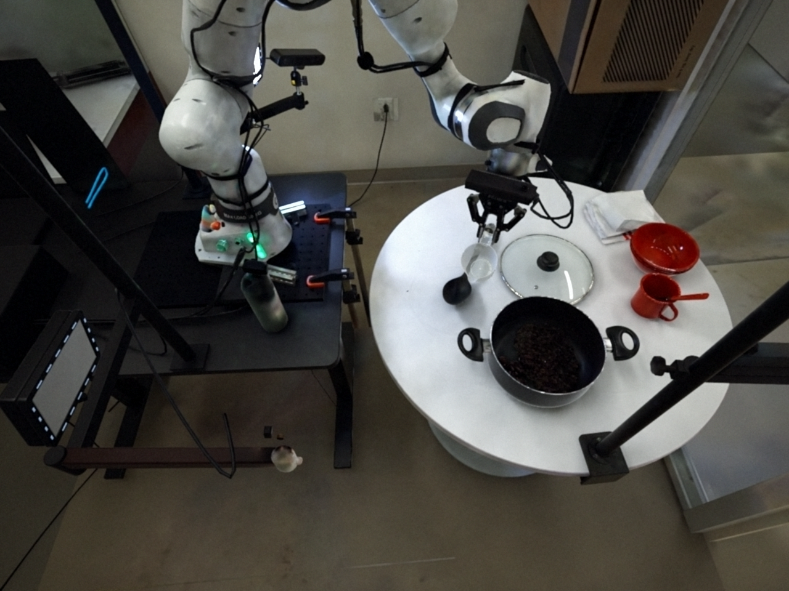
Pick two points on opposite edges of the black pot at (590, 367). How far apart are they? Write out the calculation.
Physical size ≈ 25.4 cm
Opposite edges: (515, 299), (586, 392)
Apparent size = √((586 - 515)² + (392 - 299)²) = 117 px
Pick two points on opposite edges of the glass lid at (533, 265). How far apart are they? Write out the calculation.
Physical size ≈ 24.8 cm
Opposite edges: (499, 261), (594, 273)
Apparent size = √((594 - 499)² + (273 - 261)²) = 96 px
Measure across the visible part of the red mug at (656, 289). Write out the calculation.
Physical size ≈ 11.2 cm
Opposite edges: (652, 318), (659, 273)
Apparent size = √((659 - 652)² + (318 - 273)²) = 46 px
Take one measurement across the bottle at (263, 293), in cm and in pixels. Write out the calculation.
Physical size ≈ 5.6 cm
Opposite edges: (247, 300), (275, 289)
Apparent size = √((275 - 247)² + (300 - 289)²) = 30 px
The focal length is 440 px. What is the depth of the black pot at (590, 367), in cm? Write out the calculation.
Distance from the camera = focal length × physical size / apparent size = 440 × 25.4 / 117 = 95.5 cm
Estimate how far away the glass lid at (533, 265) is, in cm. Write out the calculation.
Distance from the camera = focal length × physical size / apparent size = 440 × 24.8 / 96 = 113.7 cm
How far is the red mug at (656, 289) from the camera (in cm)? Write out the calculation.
Distance from the camera = focal length × physical size / apparent size = 440 × 11.2 / 46 = 107.1 cm
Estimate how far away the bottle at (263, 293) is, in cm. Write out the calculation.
Distance from the camera = focal length × physical size / apparent size = 440 × 5.6 / 30 = 82.1 cm
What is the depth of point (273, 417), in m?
1.75
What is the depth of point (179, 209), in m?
1.20
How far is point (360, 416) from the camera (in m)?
1.74
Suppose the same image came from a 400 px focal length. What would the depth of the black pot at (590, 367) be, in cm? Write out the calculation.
Distance from the camera = focal length × physical size / apparent size = 400 × 25.4 / 117 = 86.8 cm
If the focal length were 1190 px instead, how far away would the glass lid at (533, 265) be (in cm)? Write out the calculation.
Distance from the camera = focal length × physical size / apparent size = 1190 × 24.8 / 96 = 307.4 cm
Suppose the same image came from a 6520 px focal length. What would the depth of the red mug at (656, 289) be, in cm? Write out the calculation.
Distance from the camera = focal length × physical size / apparent size = 6520 × 11.2 / 46 = 1587.5 cm
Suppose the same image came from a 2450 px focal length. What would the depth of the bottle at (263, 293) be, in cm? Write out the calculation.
Distance from the camera = focal length × physical size / apparent size = 2450 × 5.6 / 30 = 457.3 cm
